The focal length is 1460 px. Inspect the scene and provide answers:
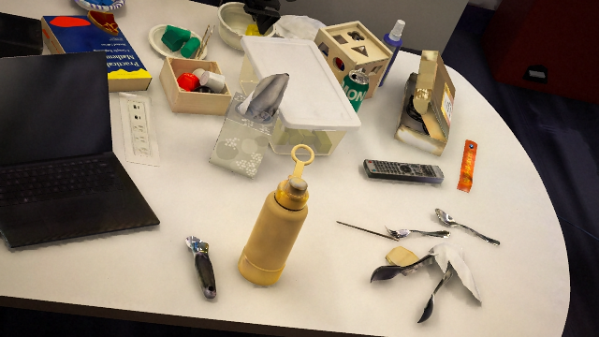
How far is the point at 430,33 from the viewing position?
524.9cm

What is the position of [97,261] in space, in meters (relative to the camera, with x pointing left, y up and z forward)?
(0.401, -0.185, 2.909)

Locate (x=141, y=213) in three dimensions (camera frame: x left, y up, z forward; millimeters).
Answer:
(328, -94, 3043)

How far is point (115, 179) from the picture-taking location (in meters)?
3.099

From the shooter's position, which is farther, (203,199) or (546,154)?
(546,154)

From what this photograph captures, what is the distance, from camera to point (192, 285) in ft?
9.672

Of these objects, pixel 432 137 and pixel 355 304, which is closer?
pixel 355 304

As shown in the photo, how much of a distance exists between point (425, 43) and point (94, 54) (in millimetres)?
2334

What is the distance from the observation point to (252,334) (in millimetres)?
3616

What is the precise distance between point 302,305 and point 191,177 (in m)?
0.411

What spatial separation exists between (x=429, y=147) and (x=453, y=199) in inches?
6.86

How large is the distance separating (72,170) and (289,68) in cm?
64.4

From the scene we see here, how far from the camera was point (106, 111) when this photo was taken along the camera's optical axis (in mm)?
3154

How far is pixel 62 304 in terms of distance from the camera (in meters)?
2.793

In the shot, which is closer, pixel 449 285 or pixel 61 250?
pixel 61 250

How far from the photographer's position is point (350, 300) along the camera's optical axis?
10.106 ft

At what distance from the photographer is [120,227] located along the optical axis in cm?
298.9
